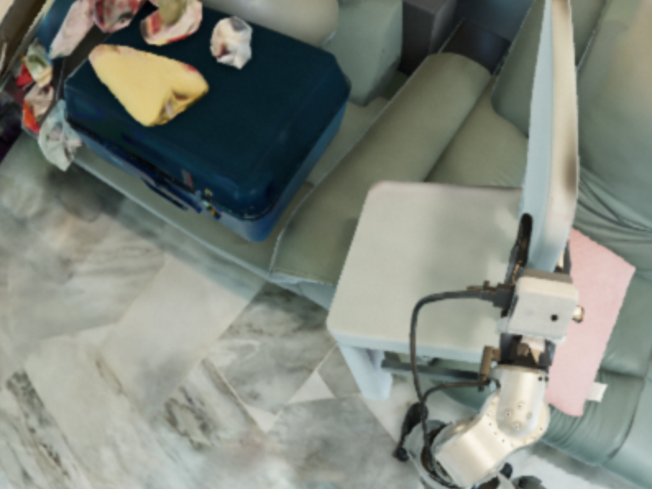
- Compute the depth of pixel [378, 158] in camera coordinates. Give it in metres.
- Depth: 1.25 m.
- What depth does the camera see the yellow wedge at [161, 89] at? Give it in metres.
- Estimated at 1.11 m.
- Depth reading at pixel [169, 251]? Give it in metres.
- Depth: 1.84 m.
